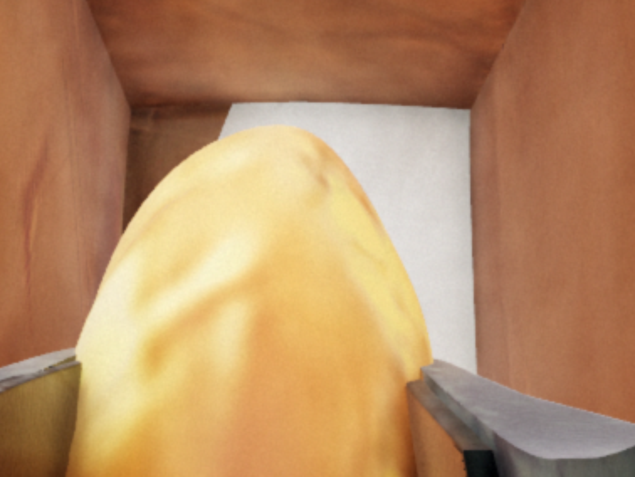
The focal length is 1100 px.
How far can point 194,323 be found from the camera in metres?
0.098

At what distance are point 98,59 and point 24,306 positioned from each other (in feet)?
0.302

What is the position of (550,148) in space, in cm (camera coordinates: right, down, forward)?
(5.6, -2.2, 26.4)

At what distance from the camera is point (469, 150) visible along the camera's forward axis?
0.359 metres

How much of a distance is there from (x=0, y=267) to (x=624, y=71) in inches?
5.00

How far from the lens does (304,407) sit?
9.2 centimetres

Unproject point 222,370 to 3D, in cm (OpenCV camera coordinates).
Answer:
(-0.8, 1.1, 9.3)

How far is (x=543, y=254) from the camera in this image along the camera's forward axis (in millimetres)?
273

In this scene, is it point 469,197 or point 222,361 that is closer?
point 222,361

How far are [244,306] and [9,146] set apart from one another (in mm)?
129

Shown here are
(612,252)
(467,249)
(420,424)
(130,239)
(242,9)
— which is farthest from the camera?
(467,249)

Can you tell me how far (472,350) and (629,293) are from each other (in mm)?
127

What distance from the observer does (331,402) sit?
93mm

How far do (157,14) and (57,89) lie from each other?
0.049m

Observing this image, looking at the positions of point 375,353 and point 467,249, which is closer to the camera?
point 375,353

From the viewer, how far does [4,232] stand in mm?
213

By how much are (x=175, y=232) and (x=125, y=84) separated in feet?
0.790

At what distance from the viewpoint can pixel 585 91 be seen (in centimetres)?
23.7

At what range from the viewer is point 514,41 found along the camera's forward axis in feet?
0.959

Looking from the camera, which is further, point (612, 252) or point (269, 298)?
point (612, 252)

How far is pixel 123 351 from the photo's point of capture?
100 millimetres

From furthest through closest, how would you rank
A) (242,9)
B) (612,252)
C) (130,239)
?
1. (242,9)
2. (612,252)
3. (130,239)

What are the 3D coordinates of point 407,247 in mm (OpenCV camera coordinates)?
(29, 3, 351)
